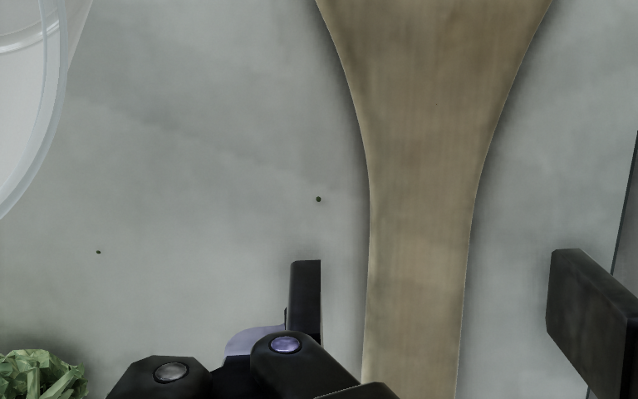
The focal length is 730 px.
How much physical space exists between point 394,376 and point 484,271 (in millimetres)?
36

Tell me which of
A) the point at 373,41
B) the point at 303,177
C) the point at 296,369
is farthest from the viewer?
the point at 303,177

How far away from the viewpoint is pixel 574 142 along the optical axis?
160 millimetres

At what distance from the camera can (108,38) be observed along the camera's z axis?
0.141 meters

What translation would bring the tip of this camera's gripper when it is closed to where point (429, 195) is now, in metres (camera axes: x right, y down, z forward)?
(-0.003, -0.021, -0.015)

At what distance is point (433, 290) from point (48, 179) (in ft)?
0.296

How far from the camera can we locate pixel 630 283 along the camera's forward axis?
0.195 m

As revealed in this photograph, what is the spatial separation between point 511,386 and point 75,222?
0.401 feet

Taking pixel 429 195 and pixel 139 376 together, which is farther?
pixel 429 195

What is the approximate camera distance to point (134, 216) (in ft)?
0.534

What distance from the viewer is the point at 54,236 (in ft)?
0.538

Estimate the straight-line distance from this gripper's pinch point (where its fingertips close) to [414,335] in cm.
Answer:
1.4

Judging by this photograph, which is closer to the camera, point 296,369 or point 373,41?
point 296,369

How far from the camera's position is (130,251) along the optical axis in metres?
0.167

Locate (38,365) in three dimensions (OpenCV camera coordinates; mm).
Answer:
(-65, 39, 169)

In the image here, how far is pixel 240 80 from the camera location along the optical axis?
0.484ft

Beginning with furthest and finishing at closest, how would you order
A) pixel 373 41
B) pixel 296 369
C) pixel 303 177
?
pixel 303 177, pixel 373 41, pixel 296 369

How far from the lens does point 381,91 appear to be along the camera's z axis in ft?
0.472

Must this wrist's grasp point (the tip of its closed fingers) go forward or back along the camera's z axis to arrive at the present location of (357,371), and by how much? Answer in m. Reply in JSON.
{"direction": "forward", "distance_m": 0.020}

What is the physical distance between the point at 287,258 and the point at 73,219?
4.9cm

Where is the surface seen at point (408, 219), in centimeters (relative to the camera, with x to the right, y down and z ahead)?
(2.0, 0.4, 16.0)

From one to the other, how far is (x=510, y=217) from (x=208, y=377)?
87 millimetres

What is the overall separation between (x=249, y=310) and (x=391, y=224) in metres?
0.044

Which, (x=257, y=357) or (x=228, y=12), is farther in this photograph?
(x=228, y=12)

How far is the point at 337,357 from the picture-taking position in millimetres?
189

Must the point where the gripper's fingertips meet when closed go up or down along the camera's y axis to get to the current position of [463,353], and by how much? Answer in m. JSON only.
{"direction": "down", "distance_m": 0.020}

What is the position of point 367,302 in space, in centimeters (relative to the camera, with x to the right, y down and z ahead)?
(1.2, 2.5, 17.4)
